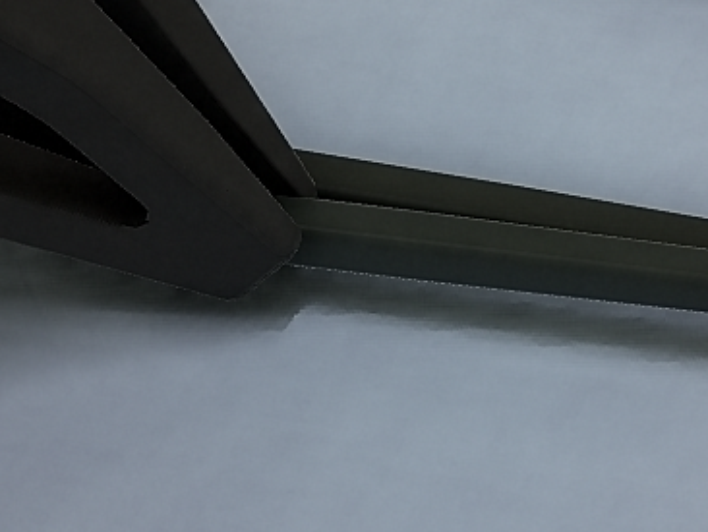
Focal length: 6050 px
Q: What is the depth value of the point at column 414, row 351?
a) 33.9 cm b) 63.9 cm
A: b) 63.9 cm
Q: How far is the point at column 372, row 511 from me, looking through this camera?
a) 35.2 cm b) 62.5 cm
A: b) 62.5 cm
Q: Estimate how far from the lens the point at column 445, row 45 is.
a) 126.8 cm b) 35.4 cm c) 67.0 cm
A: c) 67.0 cm
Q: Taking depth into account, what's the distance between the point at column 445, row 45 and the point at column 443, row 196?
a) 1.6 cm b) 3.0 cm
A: b) 3.0 cm
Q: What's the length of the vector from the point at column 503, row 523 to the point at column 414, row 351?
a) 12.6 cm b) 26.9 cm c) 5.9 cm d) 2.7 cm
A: d) 2.7 cm
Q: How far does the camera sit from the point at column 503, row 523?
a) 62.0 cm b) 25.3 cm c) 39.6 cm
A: a) 62.0 cm
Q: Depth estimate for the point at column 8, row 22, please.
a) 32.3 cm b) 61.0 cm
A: b) 61.0 cm
